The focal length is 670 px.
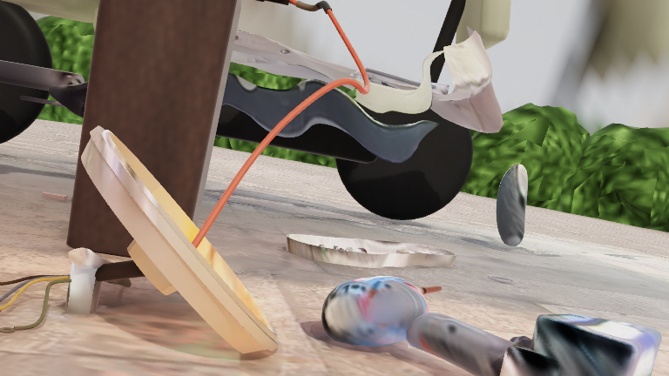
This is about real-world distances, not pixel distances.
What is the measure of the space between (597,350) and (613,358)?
0.036 feet

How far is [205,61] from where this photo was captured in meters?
0.74

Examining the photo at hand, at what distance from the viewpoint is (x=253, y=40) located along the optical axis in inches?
49.91

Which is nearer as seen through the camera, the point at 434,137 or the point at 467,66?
the point at 467,66

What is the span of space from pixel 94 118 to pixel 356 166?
48.45 inches

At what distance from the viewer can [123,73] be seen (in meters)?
0.73

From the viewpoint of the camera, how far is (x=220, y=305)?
0.43 metres

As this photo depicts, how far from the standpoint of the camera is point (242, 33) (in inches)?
49.79

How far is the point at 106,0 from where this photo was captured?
72.6cm

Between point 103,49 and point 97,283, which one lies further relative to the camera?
point 103,49

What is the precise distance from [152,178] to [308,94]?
749 mm

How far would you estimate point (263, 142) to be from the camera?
0.57m

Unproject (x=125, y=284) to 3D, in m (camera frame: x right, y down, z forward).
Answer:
(-0.177, 0.081, 0.562)

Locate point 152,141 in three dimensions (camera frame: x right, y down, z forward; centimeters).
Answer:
(-20.3, -5.2, 74.3)

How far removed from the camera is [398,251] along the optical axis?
1.15 meters

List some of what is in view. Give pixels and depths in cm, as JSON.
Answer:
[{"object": "scooter", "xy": [403, 151], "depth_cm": 141.4}, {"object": "orange cable", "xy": [334, 83], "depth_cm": 61.1}, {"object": "long shallow cover", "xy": [362, 249], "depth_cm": 100.4}, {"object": "blue cordless impact driver", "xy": [347, 312], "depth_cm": 53.8}]

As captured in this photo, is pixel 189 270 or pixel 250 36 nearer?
pixel 189 270

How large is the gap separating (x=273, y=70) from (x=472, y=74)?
0.48 m
